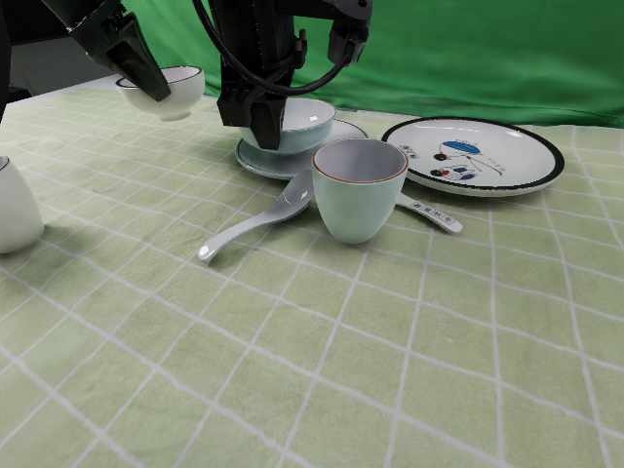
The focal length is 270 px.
* **the plain white spoon near [301, 195] camera depth (centimetres):** 28.3
* **nearer of the white bowl near [180, 98] and the light blue cup near [353, 207]:** light blue cup
* **the white plate near [470, 158] depth (centimetres):** 33.8
* **the spot at [150, 393] observed depth (centimetres):** 15.5
* **the spot at [16, 191] z distance from camera (centimetres):** 22.2
* **farther from lens, the spot at [526, 226] or the spot at [317, 444]:** spot at [526, 226]
* **estimated depth of the spot at [425, 27] (centimetres):** 39.4
* **camera-to-spot at [71, 448] distance (centimetres):** 13.5
